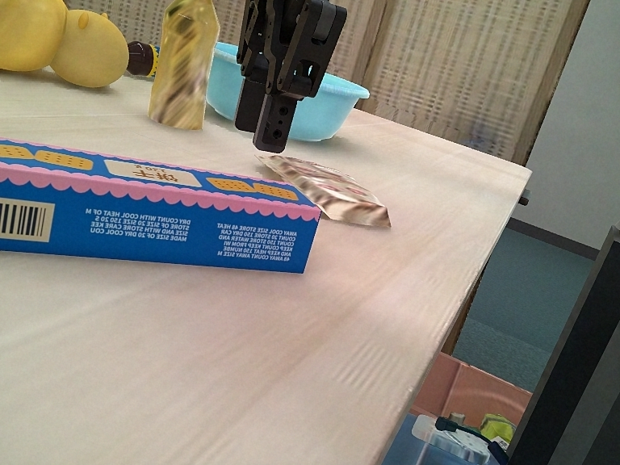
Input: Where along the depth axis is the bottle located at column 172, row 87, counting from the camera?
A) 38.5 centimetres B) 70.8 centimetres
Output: B) 70.8 centimetres
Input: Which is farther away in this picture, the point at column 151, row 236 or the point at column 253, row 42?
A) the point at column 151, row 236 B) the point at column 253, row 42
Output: B) the point at column 253, row 42
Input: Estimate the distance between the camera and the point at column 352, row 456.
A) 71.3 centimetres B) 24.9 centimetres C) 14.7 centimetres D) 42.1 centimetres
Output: B) 24.9 centimetres
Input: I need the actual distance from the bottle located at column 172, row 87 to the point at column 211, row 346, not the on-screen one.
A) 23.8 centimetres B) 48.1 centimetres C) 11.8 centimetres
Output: B) 48.1 centimetres
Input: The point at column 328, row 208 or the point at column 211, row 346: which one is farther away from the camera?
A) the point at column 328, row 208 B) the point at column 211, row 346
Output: A) the point at column 328, row 208
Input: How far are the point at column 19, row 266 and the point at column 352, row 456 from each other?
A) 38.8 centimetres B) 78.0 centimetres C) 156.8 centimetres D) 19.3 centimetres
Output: D) 19.3 centimetres
